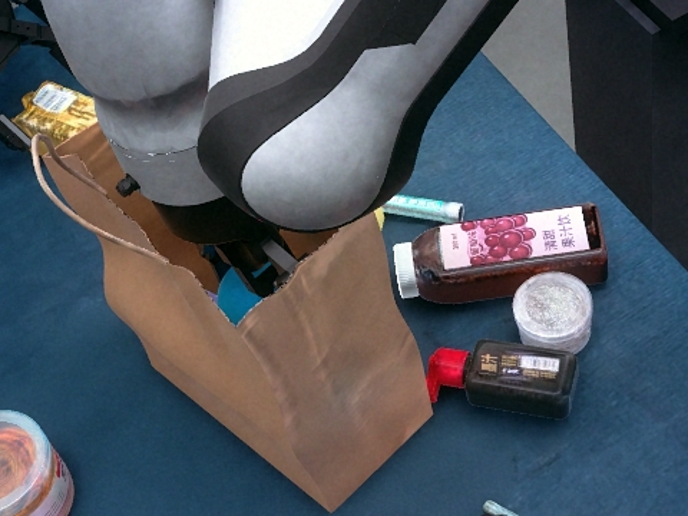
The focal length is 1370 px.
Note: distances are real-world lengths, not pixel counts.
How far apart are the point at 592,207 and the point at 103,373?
1.304ft

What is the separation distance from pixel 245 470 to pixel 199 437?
4.8 cm

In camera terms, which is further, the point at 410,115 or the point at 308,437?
the point at 308,437

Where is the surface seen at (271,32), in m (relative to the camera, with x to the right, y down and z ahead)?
(-0.033, -0.102, 0.620)

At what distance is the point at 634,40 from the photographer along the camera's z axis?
4.008 ft

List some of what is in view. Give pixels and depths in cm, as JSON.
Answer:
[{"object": "black bottle", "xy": [523, 369], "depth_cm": 96.5}, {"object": "dark bottle", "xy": [483, 271], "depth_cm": 101.6}]

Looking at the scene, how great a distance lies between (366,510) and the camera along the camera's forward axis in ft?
3.15

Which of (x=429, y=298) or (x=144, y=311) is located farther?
(x=429, y=298)

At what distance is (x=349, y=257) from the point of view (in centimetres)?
81.8

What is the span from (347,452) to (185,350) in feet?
0.42

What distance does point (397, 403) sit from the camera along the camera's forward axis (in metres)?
0.94

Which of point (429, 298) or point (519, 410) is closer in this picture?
point (519, 410)

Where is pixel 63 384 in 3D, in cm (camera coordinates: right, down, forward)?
(-21.8, 9.9, 107.1)

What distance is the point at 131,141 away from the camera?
72.6cm

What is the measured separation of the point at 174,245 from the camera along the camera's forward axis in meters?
1.01

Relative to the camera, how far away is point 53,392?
1068mm

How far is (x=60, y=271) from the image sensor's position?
1141 millimetres

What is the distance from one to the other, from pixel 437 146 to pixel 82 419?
1.201ft
